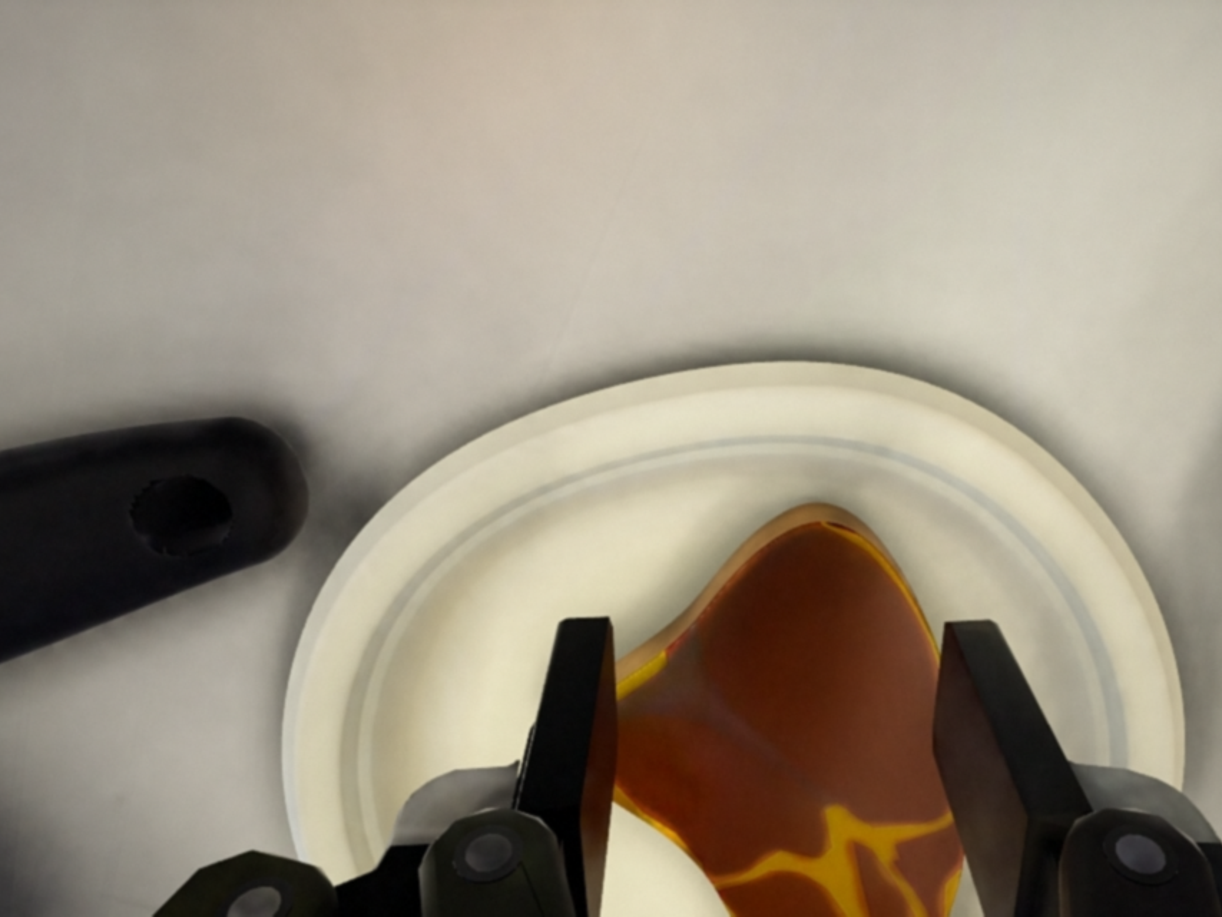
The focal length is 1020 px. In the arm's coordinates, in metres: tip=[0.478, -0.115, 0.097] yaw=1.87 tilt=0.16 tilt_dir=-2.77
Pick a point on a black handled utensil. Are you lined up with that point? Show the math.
Black handled utensil: pixel (68, 517)
Where the gripper would land: (760, 594)
Gap right in the picture ≈ -0.105 m
Gap up in the picture ≈ 0.015 m
Picture right, in the arm's axes = (cos(yaw), sin(yaw)) = (cos(1.87), sin(1.87)) = (-0.295, 0.956)
Picture up, in the arm's axes = (-sin(yaw), cos(yaw)) = (-0.956, -0.295)
Move = gap right · picture right + gap up · picture up = -0.105 · (-0.295, 0.956) + 0.015 · (-0.956, -0.295) = (0.017, -0.105) m
Target = tip + move = (0.478, -0.115) + (0.017, -0.105) = (0.495, -0.220) m
Distance to move = √(0.017² + (-0.105)²) = 0.106 m
Lined up (within 0.02 m)? 0.106 ≥ 0.02, so no
